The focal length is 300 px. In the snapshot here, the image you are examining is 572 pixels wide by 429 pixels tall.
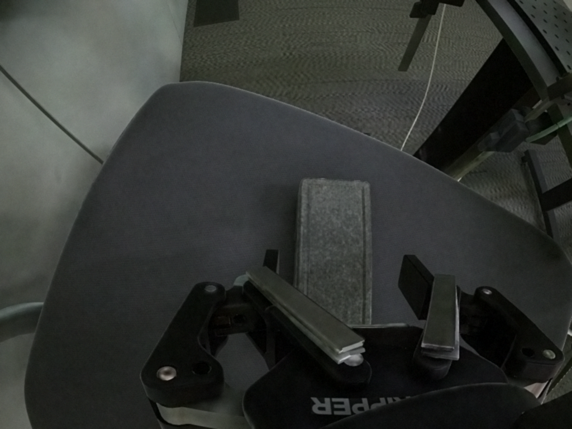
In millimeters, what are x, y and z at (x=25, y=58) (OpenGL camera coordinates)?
(-382, 228, -271)

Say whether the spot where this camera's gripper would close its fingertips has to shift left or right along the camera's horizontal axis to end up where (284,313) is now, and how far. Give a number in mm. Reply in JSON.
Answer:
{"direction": "left", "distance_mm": 33}

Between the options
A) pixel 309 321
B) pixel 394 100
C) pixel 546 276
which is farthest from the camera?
pixel 394 100

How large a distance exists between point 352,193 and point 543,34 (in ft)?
0.944

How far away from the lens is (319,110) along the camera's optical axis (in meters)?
1.127

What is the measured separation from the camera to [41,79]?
316 mm

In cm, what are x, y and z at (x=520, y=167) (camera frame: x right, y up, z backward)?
(110.9, 22.0, -107.8)

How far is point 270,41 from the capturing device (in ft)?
4.086

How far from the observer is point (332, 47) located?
1.237 m

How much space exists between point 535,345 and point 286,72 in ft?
4.264

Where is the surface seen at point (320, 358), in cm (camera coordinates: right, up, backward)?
(1.0, -4.0, -7.5)

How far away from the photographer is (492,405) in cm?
3.3

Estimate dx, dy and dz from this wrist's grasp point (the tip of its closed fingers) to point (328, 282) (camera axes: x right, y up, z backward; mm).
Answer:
(-6, -14, -7)

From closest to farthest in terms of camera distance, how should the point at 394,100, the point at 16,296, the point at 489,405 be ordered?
the point at 489,405 → the point at 16,296 → the point at 394,100

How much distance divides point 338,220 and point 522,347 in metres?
0.134

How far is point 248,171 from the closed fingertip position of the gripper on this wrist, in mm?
104

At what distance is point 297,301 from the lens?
9.5cm

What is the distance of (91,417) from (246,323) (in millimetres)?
194

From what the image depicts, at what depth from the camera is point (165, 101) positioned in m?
0.238

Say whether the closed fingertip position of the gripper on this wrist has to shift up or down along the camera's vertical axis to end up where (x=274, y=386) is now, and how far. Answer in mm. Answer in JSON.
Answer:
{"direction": "down", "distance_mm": 18}

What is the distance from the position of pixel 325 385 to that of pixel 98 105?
651mm

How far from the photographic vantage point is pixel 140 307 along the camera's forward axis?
19.4 cm

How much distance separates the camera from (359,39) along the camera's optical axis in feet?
4.130

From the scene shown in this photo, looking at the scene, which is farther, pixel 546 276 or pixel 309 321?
pixel 546 276

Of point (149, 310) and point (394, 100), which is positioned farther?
point (394, 100)

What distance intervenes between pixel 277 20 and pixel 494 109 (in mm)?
1314

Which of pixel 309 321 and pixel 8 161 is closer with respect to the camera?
pixel 309 321
